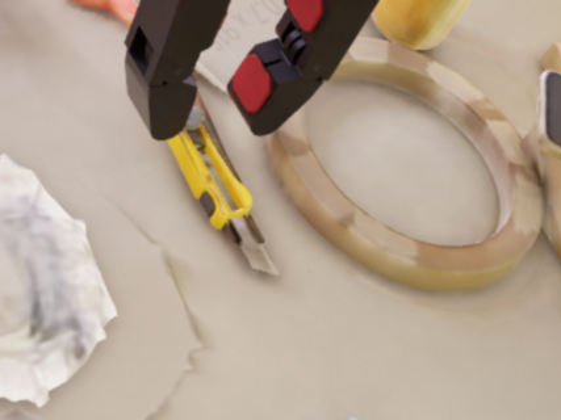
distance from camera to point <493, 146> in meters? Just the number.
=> 1.74
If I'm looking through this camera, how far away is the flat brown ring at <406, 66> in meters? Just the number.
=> 1.74
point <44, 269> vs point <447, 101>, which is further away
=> point <447, 101>
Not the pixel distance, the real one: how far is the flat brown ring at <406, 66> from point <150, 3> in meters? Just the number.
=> 0.30
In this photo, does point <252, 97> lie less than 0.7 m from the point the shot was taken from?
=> No.
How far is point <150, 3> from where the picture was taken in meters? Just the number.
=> 1.50
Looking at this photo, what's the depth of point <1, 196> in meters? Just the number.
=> 1.50
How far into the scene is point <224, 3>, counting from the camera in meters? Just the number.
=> 1.48
